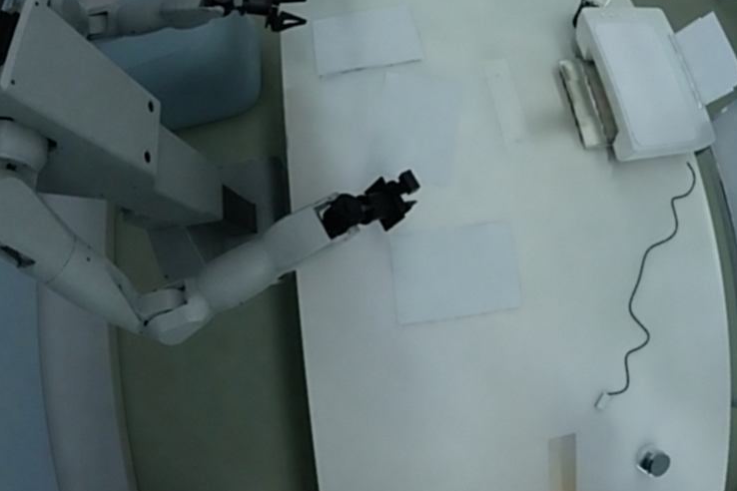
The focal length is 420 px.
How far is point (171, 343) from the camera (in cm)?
80.6
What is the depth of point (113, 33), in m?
1.00
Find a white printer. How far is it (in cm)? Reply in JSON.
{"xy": [643, 114], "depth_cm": 81.5}
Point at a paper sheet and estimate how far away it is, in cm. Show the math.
Pixel: (407, 139)
Edges: (377, 121), (455, 133)
Size in pixels = √((455 - 377)² + (133 - 121)²) = 79 px
Physical size ≈ 20.7 cm
Distance = focal length × physical size / size in pixels = 420 × 20.7 / 79 = 110.1 cm
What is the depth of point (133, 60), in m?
1.49
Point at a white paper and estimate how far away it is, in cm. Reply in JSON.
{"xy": [703, 38], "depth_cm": 74.5}
